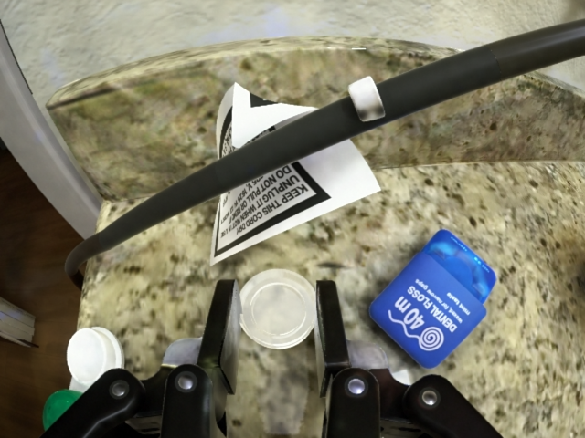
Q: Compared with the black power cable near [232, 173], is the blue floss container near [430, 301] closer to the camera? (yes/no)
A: no
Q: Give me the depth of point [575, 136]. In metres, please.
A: Depth: 0.157m.
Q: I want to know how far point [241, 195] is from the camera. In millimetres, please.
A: It's about 103mm away.
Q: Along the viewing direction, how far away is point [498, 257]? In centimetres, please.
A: 13.0cm.
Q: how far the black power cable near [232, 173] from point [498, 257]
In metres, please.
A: approx 0.152m
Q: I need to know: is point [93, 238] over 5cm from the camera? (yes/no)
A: yes
